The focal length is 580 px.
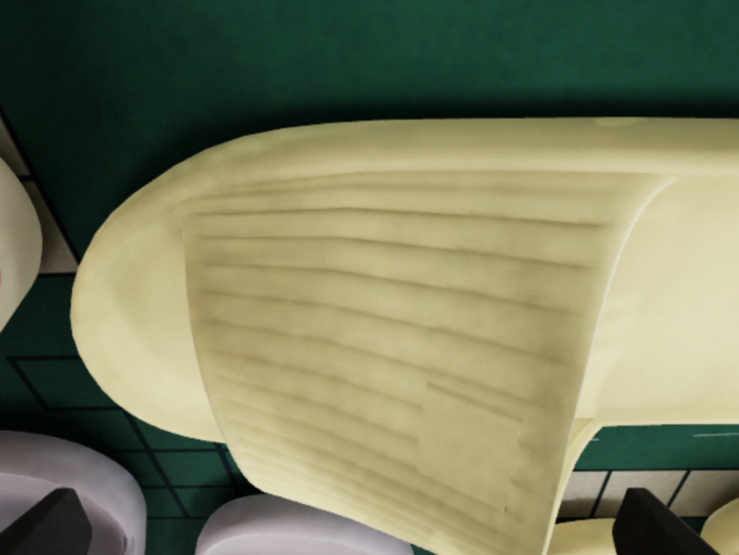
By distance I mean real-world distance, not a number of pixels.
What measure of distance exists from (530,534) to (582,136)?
0.253 ft

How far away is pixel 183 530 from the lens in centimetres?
27.8

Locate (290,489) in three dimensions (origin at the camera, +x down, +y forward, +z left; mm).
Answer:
(53, 145, 20)

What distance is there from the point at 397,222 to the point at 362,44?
41 millimetres

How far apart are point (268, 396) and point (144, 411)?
72 millimetres

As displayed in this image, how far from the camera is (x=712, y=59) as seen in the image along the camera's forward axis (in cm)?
12.2

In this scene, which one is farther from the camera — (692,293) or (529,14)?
(692,293)

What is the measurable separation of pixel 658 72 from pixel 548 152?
0.035 meters

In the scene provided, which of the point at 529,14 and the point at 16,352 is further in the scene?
the point at 16,352

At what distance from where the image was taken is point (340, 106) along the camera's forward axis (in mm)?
131

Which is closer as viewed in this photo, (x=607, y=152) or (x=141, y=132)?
(x=607, y=152)

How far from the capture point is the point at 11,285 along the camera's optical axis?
14.0 centimetres

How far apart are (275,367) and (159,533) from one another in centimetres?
21.2

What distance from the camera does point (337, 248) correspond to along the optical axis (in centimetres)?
11.0

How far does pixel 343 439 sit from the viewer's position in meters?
0.119

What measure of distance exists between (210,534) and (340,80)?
7.42 inches

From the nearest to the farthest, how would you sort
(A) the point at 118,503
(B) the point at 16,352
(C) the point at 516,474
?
(C) the point at 516,474
(B) the point at 16,352
(A) the point at 118,503

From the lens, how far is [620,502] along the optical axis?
0.815 feet

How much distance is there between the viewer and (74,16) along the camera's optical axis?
12.0 centimetres

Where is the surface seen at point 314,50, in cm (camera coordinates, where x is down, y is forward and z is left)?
(-4.8, 12.3, 1.2)

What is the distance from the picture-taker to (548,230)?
107 mm

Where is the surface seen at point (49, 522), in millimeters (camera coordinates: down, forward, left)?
(40, 96, 53)

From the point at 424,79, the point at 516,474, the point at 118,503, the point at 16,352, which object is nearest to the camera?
the point at 516,474
